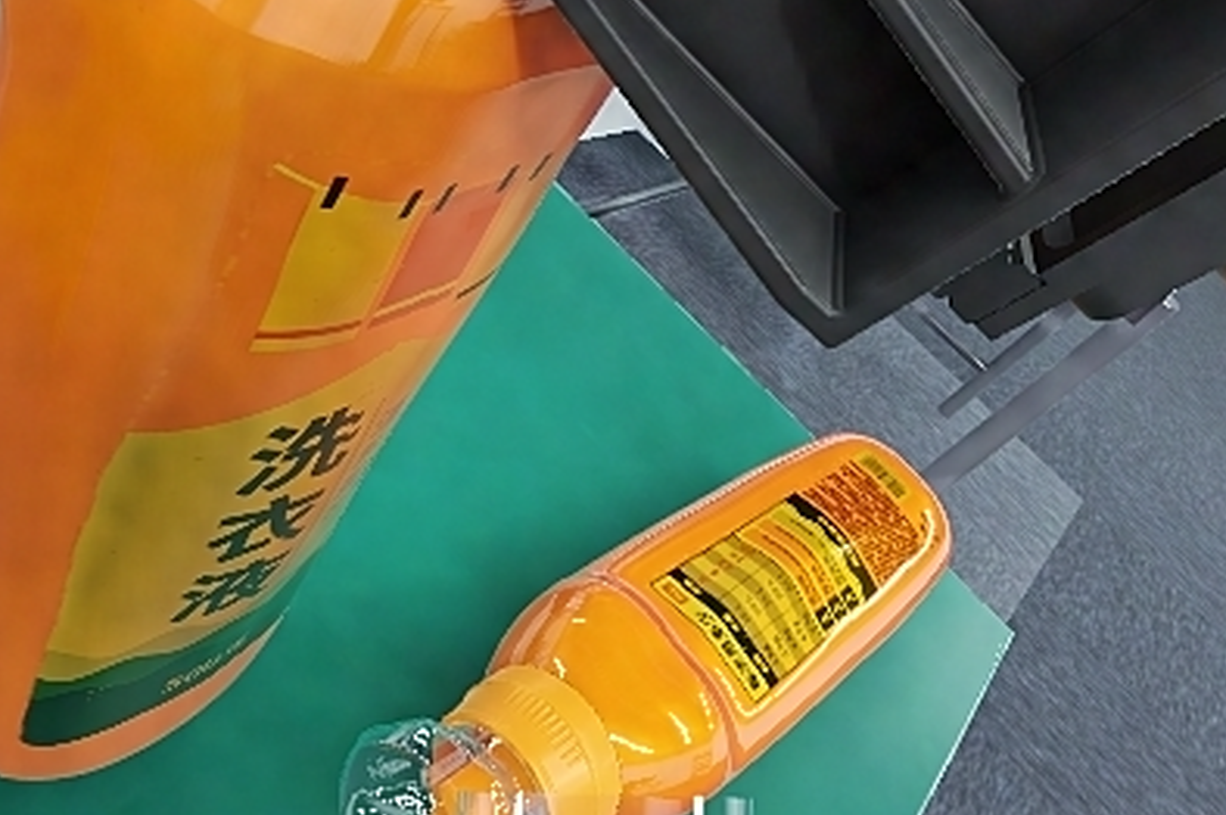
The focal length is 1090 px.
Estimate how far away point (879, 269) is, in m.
0.105
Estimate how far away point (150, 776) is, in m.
0.300
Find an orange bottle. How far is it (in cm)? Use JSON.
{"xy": [623, 670], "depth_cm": 31.8}
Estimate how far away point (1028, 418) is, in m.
1.261
